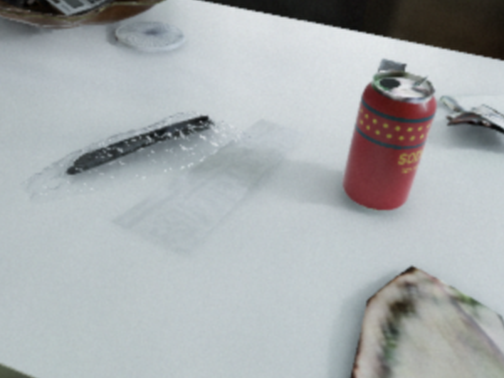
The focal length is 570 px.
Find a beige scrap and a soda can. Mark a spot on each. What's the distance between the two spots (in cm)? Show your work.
Beige scrap: at (444, 377), depth ~ 38.3 cm
Soda can: at (380, 131), depth ~ 49.7 cm
Difference across the image ~ 17.2 cm
Depth difference = 49.7 - 38.3 = 11.4 cm
Straight-line distance = sqrt(difference across the image**2 + depth difference**2) = sqrt(17.2**2 + 11.4**2) = 20.6 cm
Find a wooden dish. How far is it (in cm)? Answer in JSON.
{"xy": [120, 12], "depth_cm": 84.9}
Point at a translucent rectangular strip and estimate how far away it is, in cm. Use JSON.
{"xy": [244, 165], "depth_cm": 58.9}
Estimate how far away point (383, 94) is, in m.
0.488
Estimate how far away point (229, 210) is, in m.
0.530
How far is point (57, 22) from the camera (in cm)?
79.8
